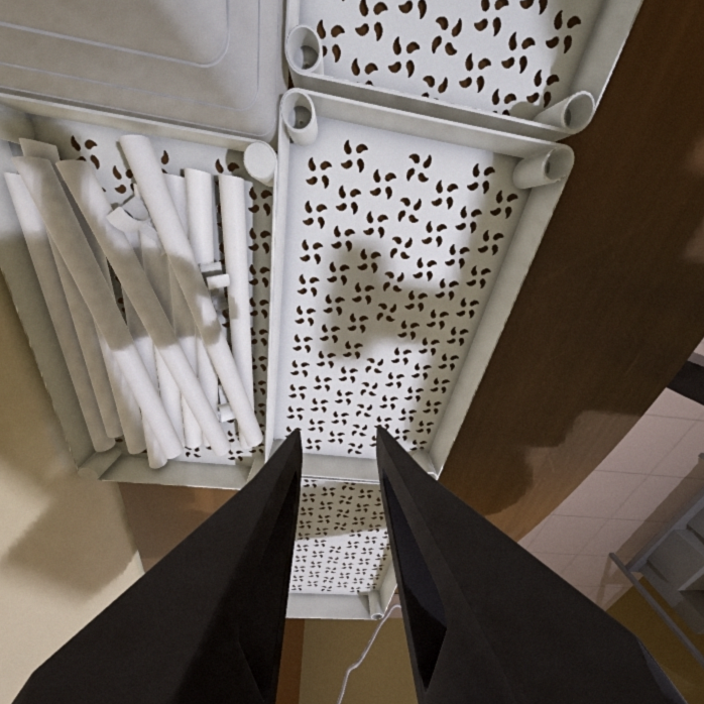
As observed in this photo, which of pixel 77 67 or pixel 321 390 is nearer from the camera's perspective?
pixel 77 67

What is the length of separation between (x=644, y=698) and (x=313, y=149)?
0.249 m

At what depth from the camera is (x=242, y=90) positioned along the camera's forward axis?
0.344 feet

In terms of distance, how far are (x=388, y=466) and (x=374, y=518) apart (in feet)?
1.199

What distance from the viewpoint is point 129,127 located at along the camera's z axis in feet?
0.510

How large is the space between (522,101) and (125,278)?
0.321 metres

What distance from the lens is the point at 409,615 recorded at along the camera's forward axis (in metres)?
0.073

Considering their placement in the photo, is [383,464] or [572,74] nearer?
[383,464]

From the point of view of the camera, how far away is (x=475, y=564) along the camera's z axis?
0.045 m

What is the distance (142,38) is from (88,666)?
0.153 meters

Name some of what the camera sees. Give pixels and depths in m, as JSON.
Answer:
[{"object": "white rod", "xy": [238, 399], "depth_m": 0.238}]

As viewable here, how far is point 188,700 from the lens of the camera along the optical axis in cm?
3.2

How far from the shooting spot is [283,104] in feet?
0.474

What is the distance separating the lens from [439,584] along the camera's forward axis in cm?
5.0

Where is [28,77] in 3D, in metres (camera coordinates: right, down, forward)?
(-0.163, -0.139, 0.112)

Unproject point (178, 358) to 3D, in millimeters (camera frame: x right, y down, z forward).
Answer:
(-154, 3, 216)

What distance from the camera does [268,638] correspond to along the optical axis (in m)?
0.069

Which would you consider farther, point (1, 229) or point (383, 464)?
point (1, 229)
